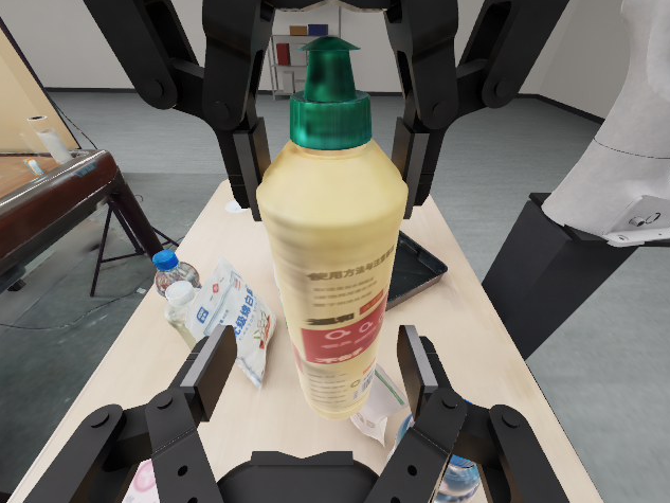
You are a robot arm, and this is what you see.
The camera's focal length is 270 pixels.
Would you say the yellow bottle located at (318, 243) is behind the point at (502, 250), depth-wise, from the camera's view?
No.

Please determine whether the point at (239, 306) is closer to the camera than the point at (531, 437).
No.

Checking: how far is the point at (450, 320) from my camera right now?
49.7 cm.

